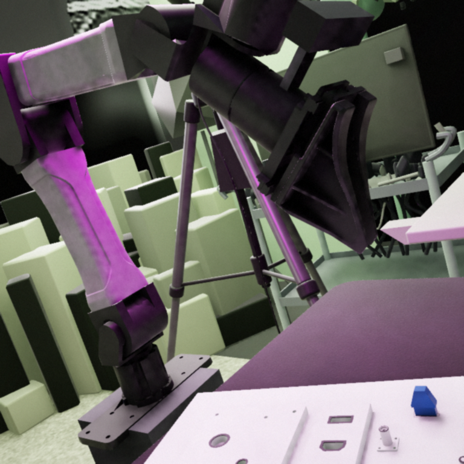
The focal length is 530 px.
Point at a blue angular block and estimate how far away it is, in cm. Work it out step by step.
Location: (425, 406)
Edge pixels: (424, 416), (425, 385)
Size in pixels = √((425 - 424)² + (416 - 385)²) = 31 px
Physical size ≈ 2.9 cm
Distance from the camera = focal length · physical size / size in pixels = 530 · 2.9 / 31 = 49.6 cm
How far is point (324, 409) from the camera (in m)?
0.52
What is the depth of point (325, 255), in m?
2.30
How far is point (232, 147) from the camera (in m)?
1.10
